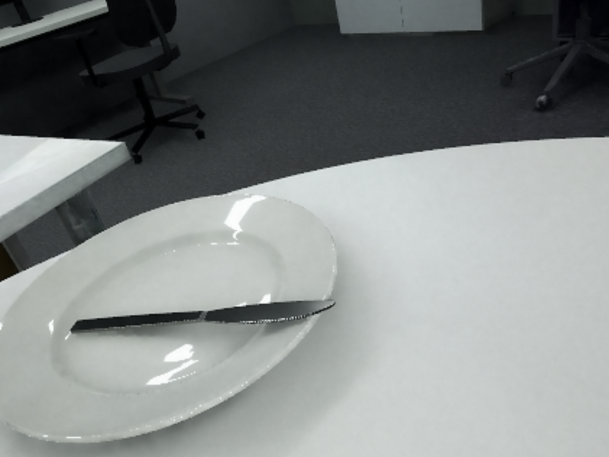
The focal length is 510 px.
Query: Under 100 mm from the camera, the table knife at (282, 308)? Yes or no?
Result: no
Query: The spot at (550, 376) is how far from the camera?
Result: 277 mm
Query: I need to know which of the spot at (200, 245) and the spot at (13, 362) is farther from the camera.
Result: the spot at (200, 245)
